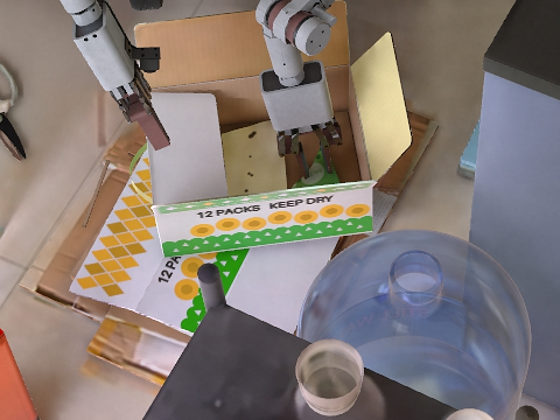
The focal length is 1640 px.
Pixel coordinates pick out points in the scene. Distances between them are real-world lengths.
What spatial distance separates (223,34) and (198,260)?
1.033ft

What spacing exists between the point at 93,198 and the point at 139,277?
7.42 inches

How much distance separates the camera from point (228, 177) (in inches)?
90.98

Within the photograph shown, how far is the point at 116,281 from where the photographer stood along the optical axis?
226.1cm

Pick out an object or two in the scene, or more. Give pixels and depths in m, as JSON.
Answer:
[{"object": "cup", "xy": [334, 368], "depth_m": 1.769}]

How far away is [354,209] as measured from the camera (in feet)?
7.307

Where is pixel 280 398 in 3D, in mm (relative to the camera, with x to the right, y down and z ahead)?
(1, 203, 1760)

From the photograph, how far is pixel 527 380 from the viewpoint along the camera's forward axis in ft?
7.118

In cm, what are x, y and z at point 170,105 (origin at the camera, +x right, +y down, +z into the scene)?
(-15.2, -14.5, 227.2)

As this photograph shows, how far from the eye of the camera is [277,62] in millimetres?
2114

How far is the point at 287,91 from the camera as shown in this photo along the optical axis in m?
2.152

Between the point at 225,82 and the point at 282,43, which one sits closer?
the point at 282,43

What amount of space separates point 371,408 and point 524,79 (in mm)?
390

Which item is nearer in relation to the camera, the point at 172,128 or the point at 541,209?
the point at 541,209

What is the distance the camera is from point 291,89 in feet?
7.052

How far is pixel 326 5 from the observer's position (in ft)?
6.719

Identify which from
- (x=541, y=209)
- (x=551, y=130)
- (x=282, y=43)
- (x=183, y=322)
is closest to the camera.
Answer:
(x=551, y=130)

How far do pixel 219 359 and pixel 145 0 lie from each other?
0.857 metres
